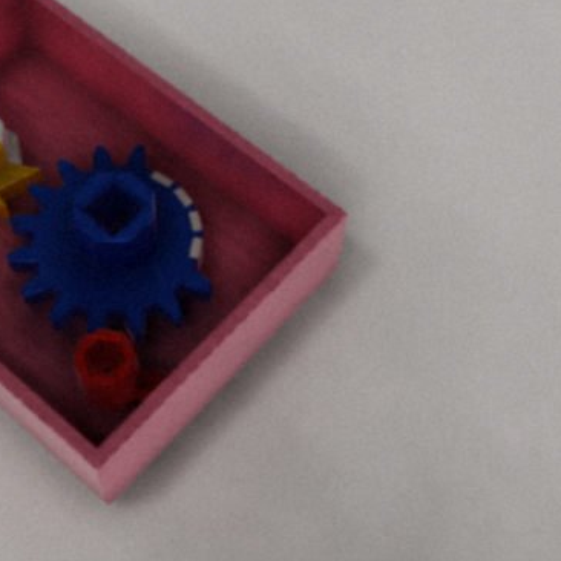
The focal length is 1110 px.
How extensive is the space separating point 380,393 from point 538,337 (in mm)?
38

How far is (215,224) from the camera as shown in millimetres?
251

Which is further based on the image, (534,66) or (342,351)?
(534,66)

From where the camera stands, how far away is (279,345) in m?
0.244

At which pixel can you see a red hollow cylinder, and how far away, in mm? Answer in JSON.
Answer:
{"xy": [124, 377], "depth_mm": 218}

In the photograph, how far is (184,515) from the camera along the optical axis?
22.5 centimetres

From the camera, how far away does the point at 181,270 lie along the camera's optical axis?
9.36 inches

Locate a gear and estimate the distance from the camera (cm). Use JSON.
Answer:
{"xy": [170, 227], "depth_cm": 24.2}

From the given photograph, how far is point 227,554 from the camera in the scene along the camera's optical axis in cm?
22.2

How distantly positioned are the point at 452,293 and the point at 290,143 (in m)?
0.054

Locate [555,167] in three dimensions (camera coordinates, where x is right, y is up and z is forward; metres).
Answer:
(0.065, 0.027, 0.269)

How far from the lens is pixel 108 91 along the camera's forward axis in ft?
0.857

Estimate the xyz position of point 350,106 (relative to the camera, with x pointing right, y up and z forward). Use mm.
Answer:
(17, 43, 274)

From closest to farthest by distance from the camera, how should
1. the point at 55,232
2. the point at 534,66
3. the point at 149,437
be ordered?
the point at 149,437 → the point at 55,232 → the point at 534,66

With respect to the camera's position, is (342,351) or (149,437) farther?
(342,351)

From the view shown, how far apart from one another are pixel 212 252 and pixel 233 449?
0.045m

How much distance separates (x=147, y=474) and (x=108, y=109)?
0.090 m

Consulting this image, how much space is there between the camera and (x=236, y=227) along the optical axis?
0.251m

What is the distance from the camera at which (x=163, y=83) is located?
0.243 metres
